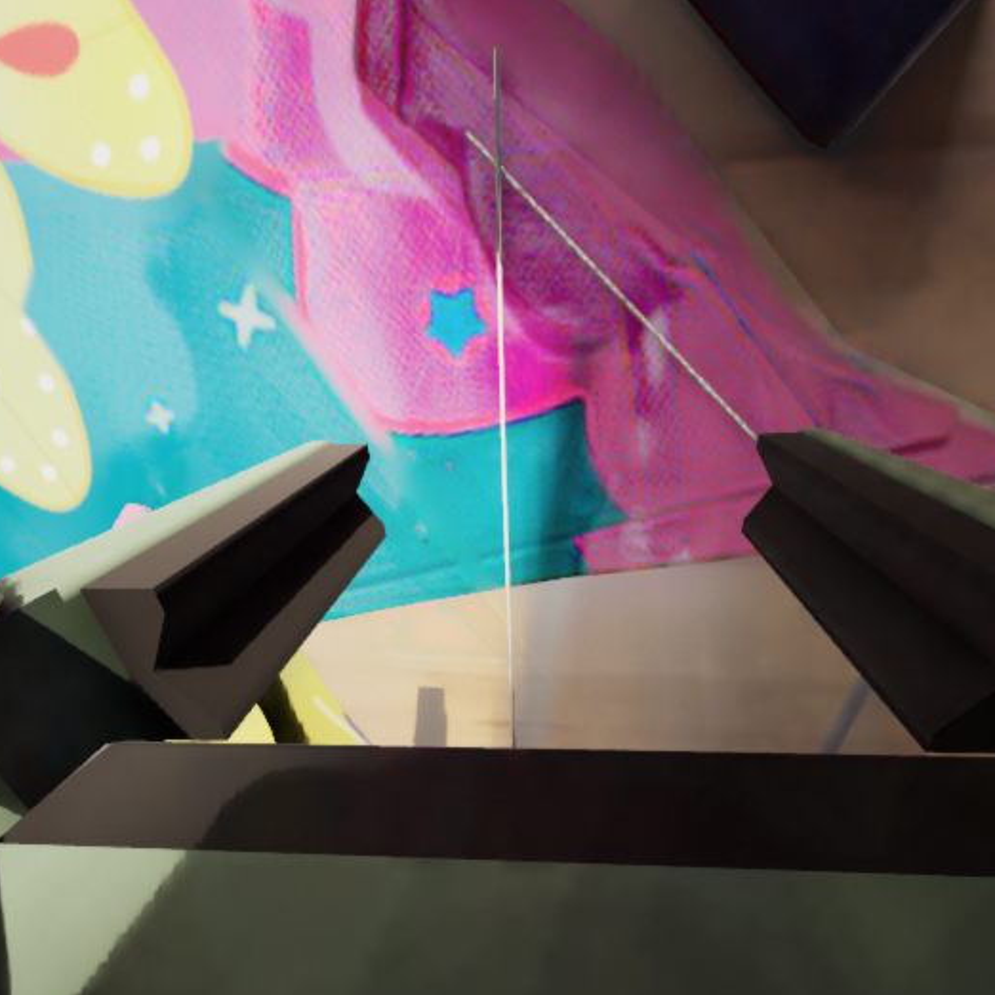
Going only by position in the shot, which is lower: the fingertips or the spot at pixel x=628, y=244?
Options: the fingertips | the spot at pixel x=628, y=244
the fingertips
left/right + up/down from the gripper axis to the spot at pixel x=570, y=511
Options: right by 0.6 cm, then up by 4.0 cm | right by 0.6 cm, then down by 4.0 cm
right by 0.6 cm, then down by 4.0 cm
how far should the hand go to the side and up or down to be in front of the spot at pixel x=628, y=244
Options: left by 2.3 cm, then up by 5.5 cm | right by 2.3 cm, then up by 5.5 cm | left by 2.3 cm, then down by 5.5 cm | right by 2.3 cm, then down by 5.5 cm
right by 2.3 cm, then up by 5.5 cm
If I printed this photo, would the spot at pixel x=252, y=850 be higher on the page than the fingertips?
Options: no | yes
no
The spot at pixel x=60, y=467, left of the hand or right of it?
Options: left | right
left
